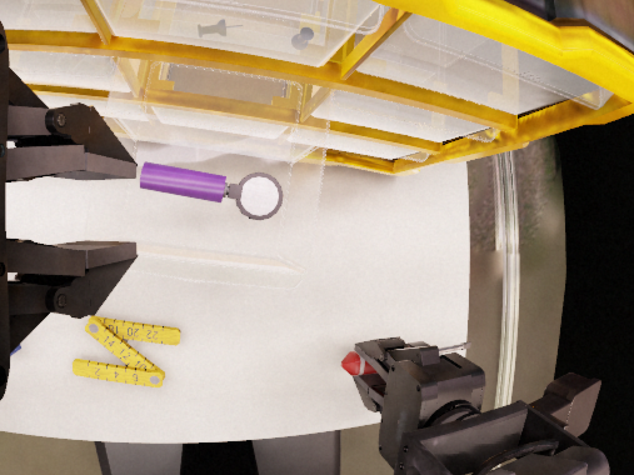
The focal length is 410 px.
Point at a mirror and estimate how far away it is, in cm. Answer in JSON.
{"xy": [250, 194], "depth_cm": 27.3}
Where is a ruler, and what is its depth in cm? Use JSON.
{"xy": [104, 334], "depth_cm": 37.1}
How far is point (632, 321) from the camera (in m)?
0.847
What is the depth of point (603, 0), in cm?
11.8
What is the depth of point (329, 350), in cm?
41.6
